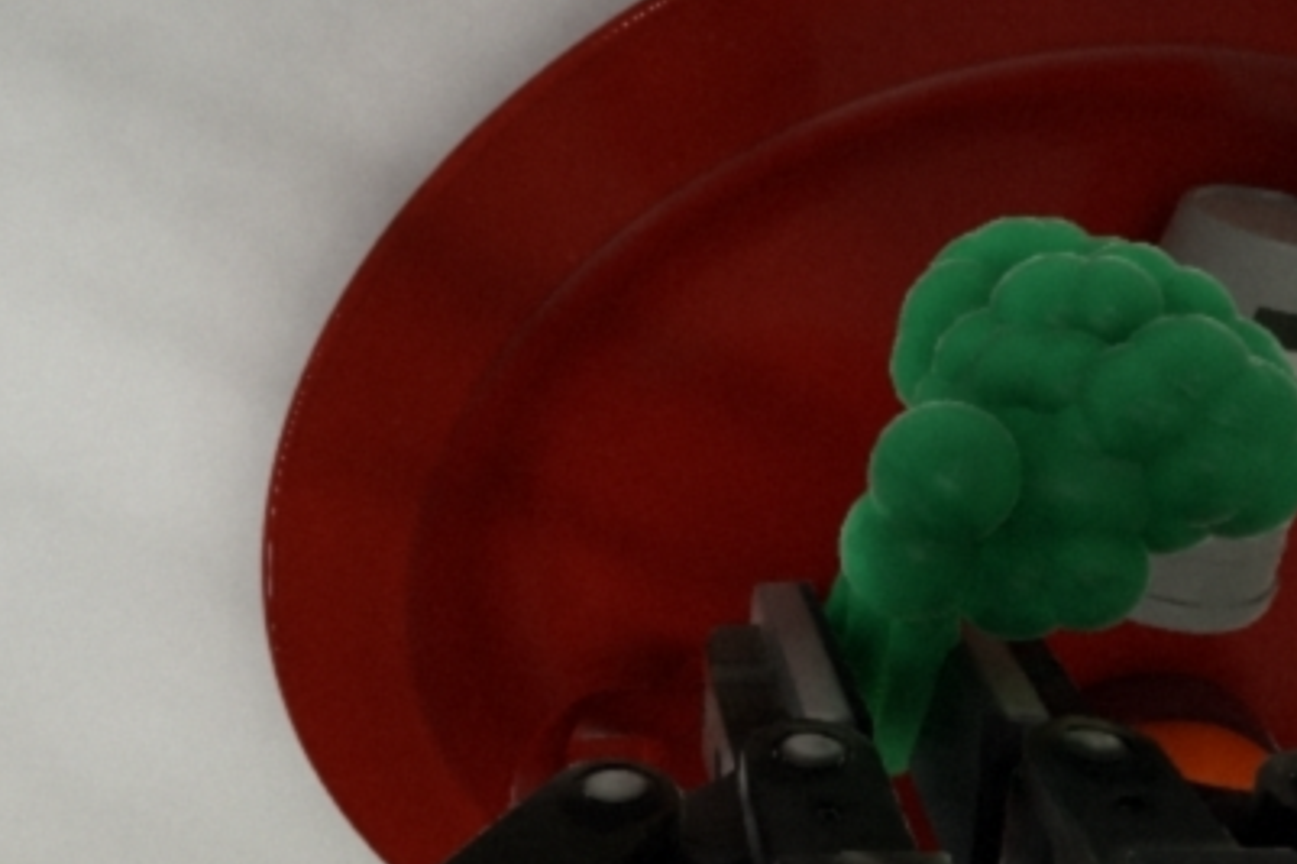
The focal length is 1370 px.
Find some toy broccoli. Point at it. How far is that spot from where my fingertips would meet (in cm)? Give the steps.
Where the fingertips would meet: at (844, 662), depth ≈ 16.7 cm
Toy broccoli: at (1017, 396), depth ≈ 12.7 cm
Forward = object depth − fingertip depth = 12.7 − 16.7 = -4.0 cm
Right of the fingertips ≈ 0.7 cm
Down from the fingertips ≈ -2.7 cm
Straight-line distance = √(forward² + right² + down²) = √((-4.0)² + 0.7² + (-2.7)²) = 4.9 cm
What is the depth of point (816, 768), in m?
0.118
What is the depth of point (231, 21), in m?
0.199
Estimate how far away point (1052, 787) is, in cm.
11.6
